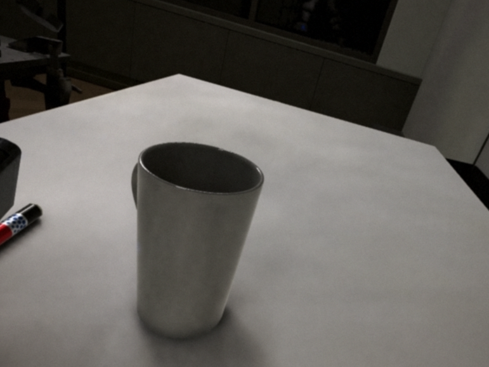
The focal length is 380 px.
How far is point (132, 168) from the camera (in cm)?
50.9
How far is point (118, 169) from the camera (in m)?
0.498
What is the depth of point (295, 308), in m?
0.345
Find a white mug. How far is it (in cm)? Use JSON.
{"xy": [174, 266], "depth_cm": 24.8}
